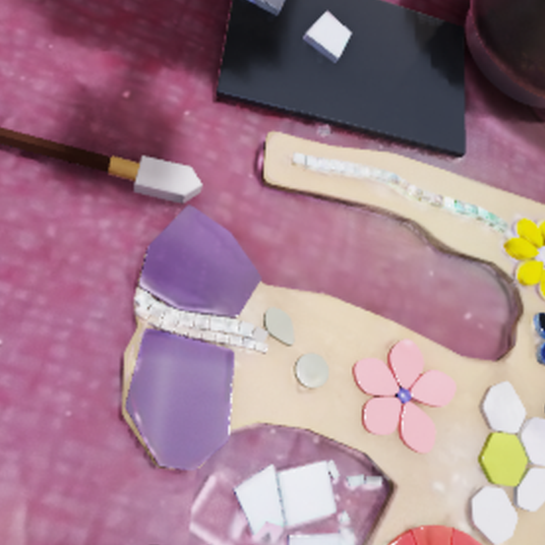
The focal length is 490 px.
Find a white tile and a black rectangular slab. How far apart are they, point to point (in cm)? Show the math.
White tile: pixel (331, 42), depth ~ 22.9 cm
Black rectangular slab: pixel (398, 101), depth ~ 23.4 cm
Difference across the image ~ 4.1 cm
Depth difference = 23.4 - 22.9 = 0.5 cm
Straight-line distance = sqrt(difference across the image**2 + depth difference**2) = sqrt(4.1**2 + 0.5**2) = 4.1 cm
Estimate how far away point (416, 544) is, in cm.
18.5
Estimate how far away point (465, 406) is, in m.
0.205
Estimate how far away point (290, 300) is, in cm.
20.0
